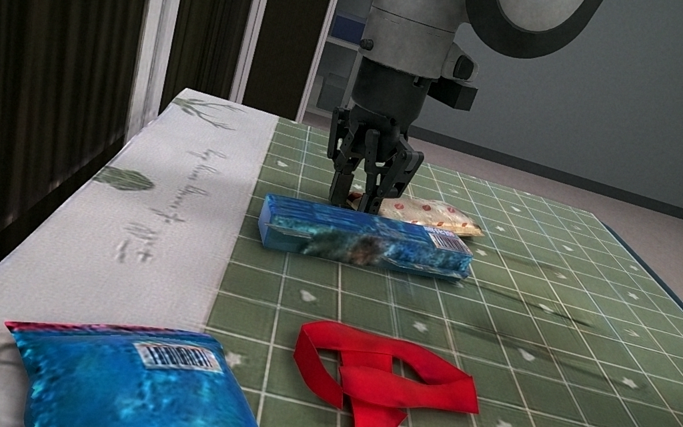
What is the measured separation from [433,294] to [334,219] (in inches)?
4.75

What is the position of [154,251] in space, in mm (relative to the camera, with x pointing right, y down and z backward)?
(-155, 31, -485)

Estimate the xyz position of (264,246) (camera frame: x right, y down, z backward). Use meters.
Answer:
(-0.071, 0.030, -0.540)

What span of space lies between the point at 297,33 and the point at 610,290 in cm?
123.7

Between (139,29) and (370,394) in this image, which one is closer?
(370,394)

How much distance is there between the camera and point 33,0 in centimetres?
72.5

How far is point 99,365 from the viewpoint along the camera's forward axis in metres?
0.315

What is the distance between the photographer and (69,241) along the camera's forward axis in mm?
461

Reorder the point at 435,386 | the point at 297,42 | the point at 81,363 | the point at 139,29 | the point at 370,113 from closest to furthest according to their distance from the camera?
1. the point at 81,363
2. the point at 435,386
3. the point at 370,113
4. the point at 139,29
5. the point at 297,42

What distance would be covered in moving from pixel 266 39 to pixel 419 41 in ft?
3.333

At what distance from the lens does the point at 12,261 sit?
418mm

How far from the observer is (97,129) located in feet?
3.024

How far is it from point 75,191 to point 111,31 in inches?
10.20

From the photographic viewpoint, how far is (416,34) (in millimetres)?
547

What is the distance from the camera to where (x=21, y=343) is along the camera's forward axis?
0.332 meters

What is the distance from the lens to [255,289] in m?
0.481

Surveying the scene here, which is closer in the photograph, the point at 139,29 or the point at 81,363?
the point at 81,363
